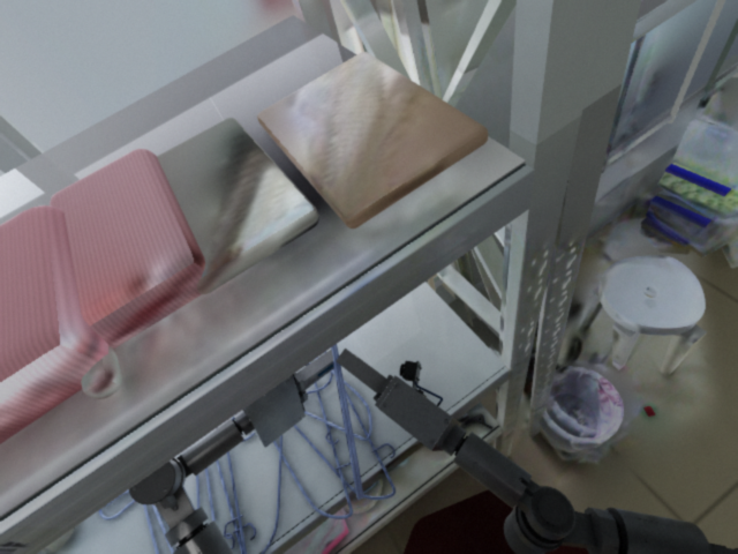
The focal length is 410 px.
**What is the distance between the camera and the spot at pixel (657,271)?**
124.9 centimeters

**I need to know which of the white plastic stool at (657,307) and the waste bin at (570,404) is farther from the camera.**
the waste bin

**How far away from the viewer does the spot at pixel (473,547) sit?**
112.1 centimeters

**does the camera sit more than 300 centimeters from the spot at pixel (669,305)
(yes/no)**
no

